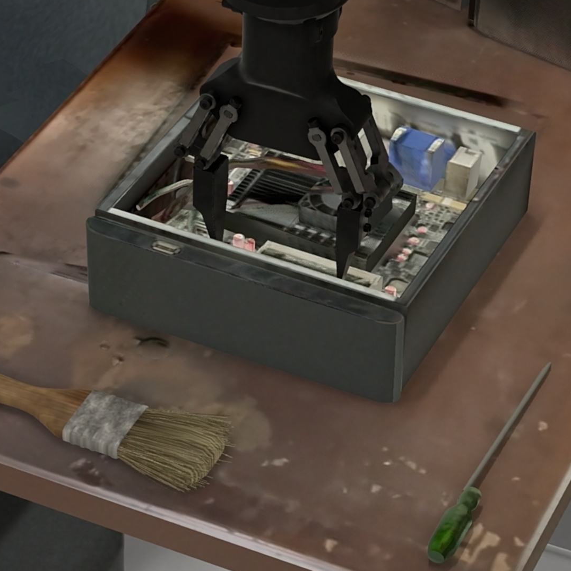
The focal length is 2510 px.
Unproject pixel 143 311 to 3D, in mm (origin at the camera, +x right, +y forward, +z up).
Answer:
(-81, 1438, -15)

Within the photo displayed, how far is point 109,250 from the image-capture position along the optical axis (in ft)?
4.675

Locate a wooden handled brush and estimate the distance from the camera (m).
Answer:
[144,429], 1.357 m

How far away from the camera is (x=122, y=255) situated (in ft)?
4.667

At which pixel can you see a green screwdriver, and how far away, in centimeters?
(447,543), 129.3 centimeters

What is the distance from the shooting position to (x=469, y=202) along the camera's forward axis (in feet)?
4.765

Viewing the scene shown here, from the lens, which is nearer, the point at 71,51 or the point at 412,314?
the point at 412,314

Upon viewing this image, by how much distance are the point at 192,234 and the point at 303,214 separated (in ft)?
0.287

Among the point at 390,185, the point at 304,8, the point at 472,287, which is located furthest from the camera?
the point at 472,287

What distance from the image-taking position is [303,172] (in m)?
1.482

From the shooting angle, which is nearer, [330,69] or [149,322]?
[330,69]

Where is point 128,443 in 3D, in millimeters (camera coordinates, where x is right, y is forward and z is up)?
(-85, 1349, -85)

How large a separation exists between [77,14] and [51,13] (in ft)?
0.077

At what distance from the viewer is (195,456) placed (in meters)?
1.336

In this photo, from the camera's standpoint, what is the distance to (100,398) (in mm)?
1376

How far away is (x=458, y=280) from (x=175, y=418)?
0.644ft

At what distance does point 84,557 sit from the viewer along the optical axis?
6.811 feet

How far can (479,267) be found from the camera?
1485 millimetres

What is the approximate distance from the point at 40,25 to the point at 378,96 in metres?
0.632
